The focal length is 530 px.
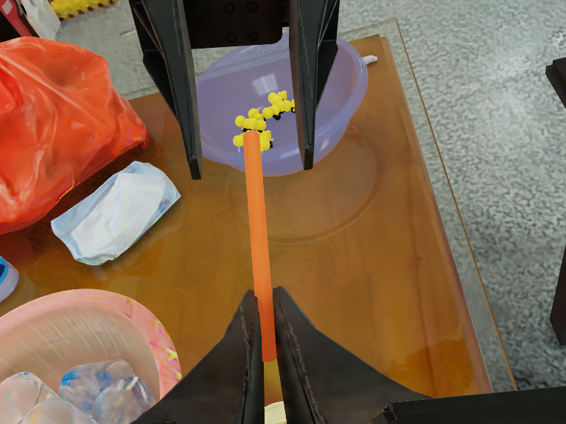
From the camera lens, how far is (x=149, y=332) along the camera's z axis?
442 millimetres

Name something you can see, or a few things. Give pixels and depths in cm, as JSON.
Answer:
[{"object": "tissue packet", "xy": [152, 191], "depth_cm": 64.7}, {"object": "orange toy flag", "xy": [252, 138], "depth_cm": 13.9}]

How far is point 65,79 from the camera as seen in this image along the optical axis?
2.385ft

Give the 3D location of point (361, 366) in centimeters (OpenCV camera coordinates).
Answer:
(1.3, 2.5, 8.4)

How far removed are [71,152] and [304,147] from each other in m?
0.561

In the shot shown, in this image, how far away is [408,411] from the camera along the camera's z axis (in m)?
0.030

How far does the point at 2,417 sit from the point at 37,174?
26.7cm

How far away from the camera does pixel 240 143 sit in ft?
2.249

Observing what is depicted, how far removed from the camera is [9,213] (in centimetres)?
61.4

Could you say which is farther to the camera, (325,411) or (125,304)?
(125,304)

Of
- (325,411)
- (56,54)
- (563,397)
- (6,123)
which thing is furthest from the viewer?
(56,54)

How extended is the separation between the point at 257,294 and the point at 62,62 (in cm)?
67.4

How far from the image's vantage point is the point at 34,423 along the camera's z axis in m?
0.459

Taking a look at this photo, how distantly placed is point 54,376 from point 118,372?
69mm

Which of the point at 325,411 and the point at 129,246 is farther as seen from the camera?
the point at 129,246

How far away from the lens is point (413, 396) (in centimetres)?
7.0

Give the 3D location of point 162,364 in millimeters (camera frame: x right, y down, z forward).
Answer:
(-95, 120, 420)

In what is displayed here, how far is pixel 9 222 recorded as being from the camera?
628 millimetres
